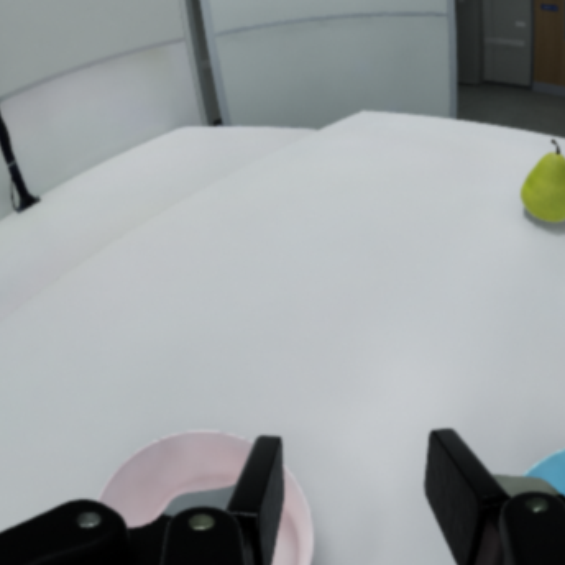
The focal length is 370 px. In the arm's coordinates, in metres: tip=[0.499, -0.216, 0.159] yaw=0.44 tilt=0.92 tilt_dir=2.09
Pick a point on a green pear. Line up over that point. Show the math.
Green pear: pixel (546, 179)
Spot straight below the gripper: (363, 542)
Error right in the image ~ 0.247 m
Error up in the image ~ 0.318 m
Image right, in the arm's axes = (cos(yaw), sin(yaw)) = (cos(0.44), sin(0.44)) = (0.905, 0.426)
Image up, in the arm's axes = (-sin(yaw), cos(yaw)) = (-0.426, 0.905)
Move = error right * image right + error up * image up = 0.247 * (0.905, 0.426) + 0.318 * (-0.426, 0.905) = (0.088, 0.393) m
New position = tip + move = (0.499, -0.216) + (0.088, 0.393) = (0.587, 0.177) m
Distance to move = sqrt(0.088**2 + 0.393**2) = 0.403 m
Lined up before the move (within 0.02 m)? 0.403 >= 0.02, so no
